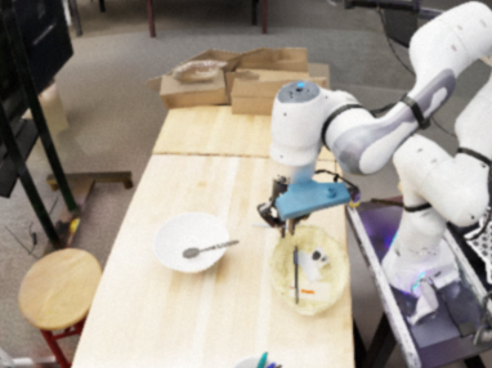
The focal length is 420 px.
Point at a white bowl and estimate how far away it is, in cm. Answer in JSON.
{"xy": [210, 229], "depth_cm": 99.6}
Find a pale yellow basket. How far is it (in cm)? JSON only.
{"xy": [312, 236], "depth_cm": 100.8}
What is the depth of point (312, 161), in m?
0.75
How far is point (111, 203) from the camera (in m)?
2.40
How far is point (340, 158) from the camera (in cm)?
68.0
